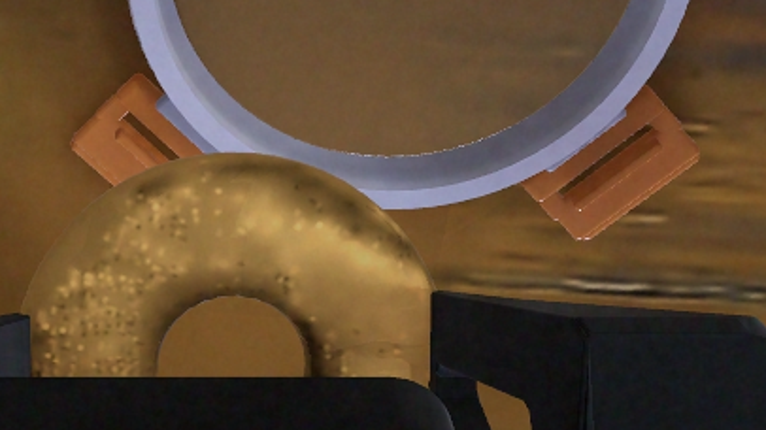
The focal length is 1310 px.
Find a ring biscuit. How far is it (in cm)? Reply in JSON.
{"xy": [112, 287], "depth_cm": 18.3}
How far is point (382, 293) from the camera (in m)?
0.18
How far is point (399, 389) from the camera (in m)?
0.11
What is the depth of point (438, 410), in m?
0.11
